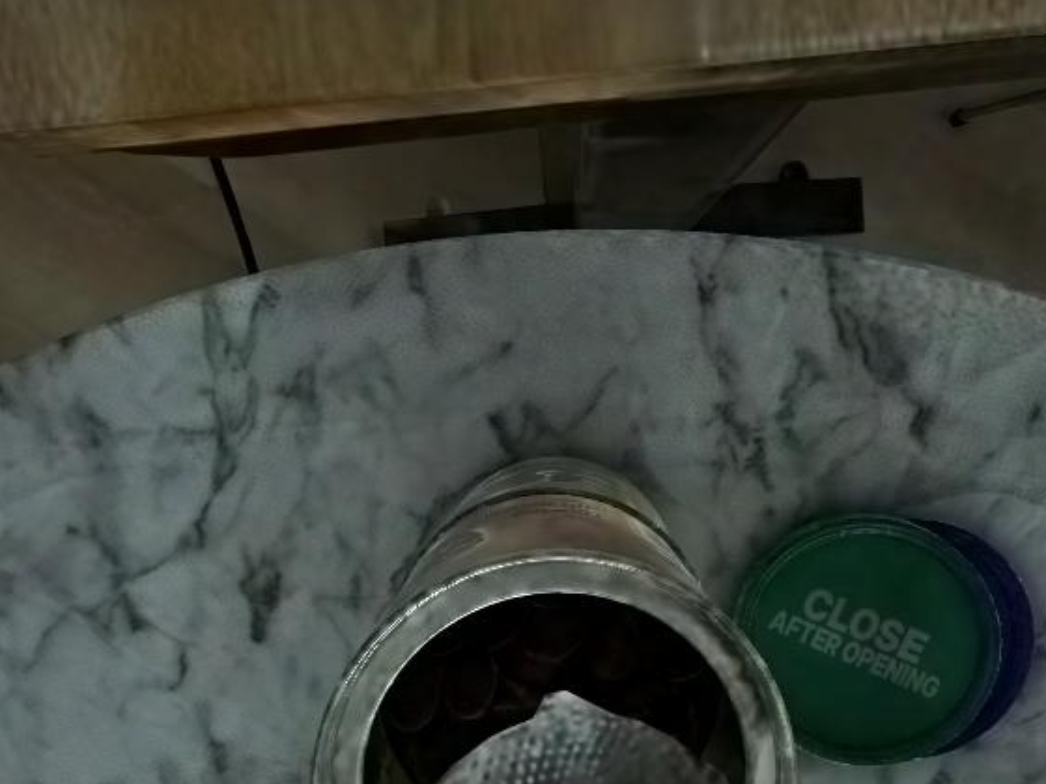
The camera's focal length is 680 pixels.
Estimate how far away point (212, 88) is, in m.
0.256
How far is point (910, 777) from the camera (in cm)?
24.9
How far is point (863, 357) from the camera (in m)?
0.236
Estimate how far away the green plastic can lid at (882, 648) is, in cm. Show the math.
True size ≈ 8.7 cm
Edges: (819, 521), (933, 751)
Size in the image = √((933 - 819)² + (751 - 521)²) = 257 px
Distance from the camera = focal length · true size / size in the image = 680 · 8.7 / 257 = 23.0 cm
